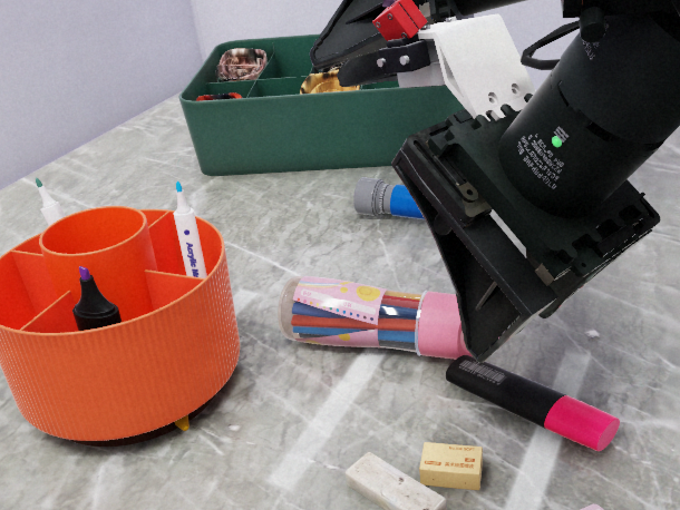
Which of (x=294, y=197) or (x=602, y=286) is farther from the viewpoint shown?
(x=294, y=197)

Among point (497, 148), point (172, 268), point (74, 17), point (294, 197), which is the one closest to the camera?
point (497, 148)

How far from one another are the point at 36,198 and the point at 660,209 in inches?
23.89

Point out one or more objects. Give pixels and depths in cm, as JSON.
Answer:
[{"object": "brown striped fabric roll", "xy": [234, 66], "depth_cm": 95.8}, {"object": "yellow eraser", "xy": [440, 461], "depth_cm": 43.1}, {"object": "beige eraser", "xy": [388, 490], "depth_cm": 41.8}]

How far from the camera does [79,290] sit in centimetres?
46.1

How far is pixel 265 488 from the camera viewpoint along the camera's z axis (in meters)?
0.443

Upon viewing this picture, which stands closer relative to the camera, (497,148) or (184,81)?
(497,148)

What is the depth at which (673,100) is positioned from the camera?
0.305 meters

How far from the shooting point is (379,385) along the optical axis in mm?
511

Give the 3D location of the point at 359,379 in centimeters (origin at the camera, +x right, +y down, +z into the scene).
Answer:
(1.3, 8.1, 51.9)

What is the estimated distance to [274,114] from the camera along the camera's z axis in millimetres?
788

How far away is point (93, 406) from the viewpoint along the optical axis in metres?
0.449

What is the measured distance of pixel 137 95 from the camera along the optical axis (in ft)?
3.381

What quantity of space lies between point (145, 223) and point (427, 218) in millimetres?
181

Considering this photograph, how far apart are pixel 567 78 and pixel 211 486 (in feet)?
0.947

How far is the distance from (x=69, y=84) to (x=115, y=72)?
0.255ft

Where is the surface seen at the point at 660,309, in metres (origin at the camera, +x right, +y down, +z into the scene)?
(0.224, 0.038, 0.556)

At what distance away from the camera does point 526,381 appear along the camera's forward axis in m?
0.478
